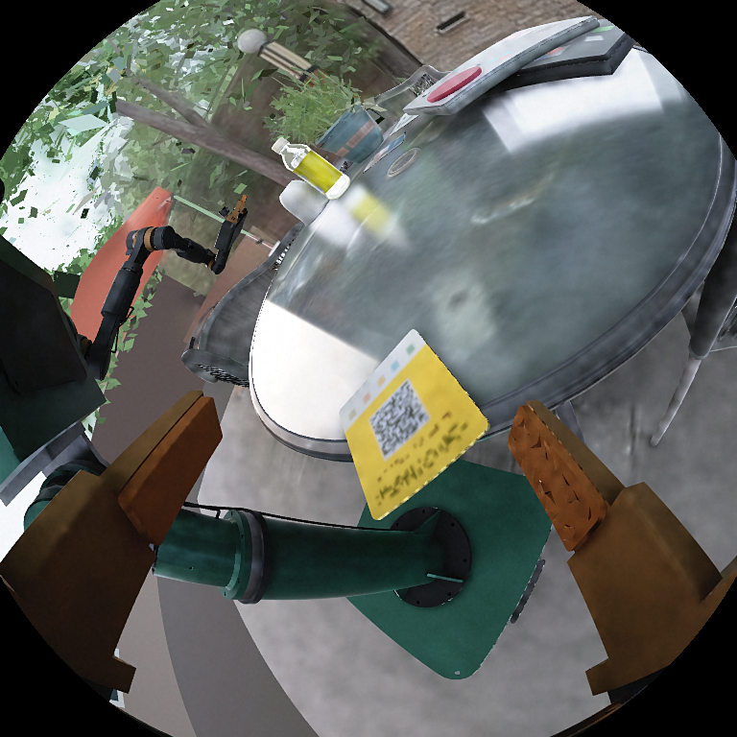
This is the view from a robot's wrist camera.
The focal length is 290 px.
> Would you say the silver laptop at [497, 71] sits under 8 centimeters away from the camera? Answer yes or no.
no
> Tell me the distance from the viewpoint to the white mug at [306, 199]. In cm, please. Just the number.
55.8
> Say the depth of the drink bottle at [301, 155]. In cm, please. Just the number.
44.0
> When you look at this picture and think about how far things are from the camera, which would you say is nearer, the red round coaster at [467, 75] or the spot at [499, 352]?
spot at [499, 352]
